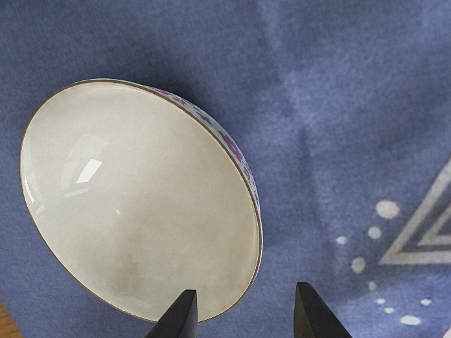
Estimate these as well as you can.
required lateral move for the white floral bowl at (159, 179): left
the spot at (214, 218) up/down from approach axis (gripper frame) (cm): down: 1.4
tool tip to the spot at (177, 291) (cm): 6.3
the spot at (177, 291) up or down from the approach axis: down
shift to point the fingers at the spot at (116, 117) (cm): left: 4.9 / up: 2.5
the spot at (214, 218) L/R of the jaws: left
